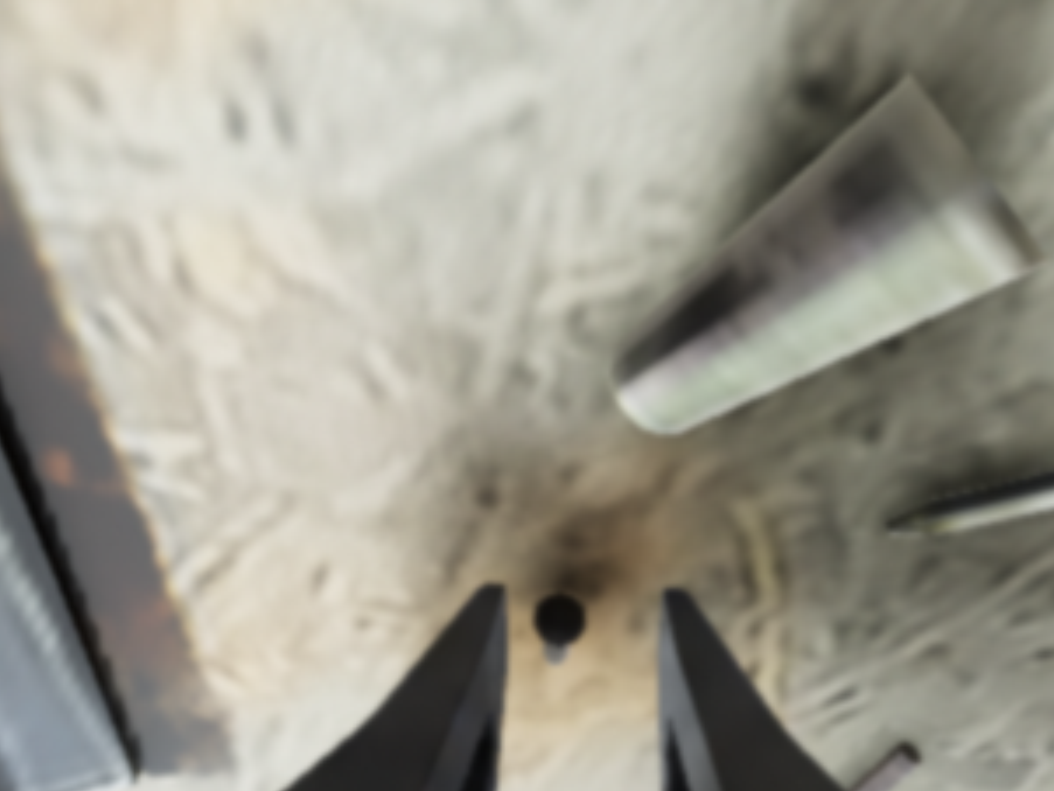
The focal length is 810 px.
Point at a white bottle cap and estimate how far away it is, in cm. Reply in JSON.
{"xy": [793, 264], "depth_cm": 7.1}
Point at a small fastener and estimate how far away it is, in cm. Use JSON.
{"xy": [555, 617], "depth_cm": 10.7}
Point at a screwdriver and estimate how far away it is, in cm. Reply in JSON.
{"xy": [999, 495], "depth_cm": 9.7}
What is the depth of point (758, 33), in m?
0.075
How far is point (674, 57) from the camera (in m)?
0.076
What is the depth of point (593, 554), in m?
0.109
